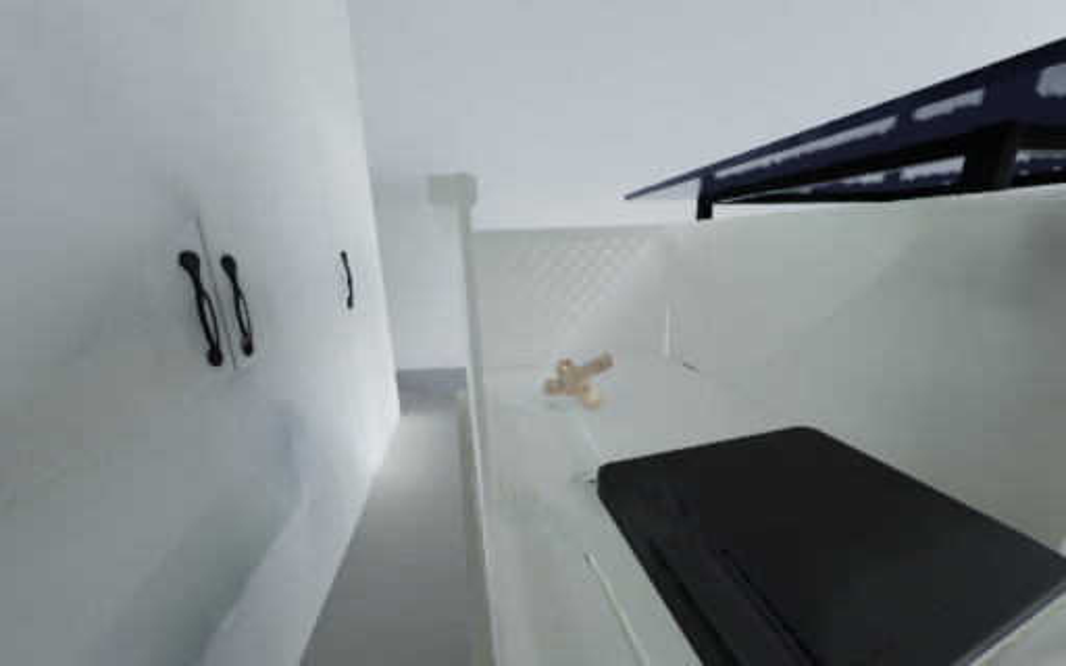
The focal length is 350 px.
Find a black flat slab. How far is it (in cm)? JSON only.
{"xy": [842, 521], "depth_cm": 20.0}
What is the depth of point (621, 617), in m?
0.17
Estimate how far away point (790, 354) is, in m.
0.34
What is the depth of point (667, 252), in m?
0.53
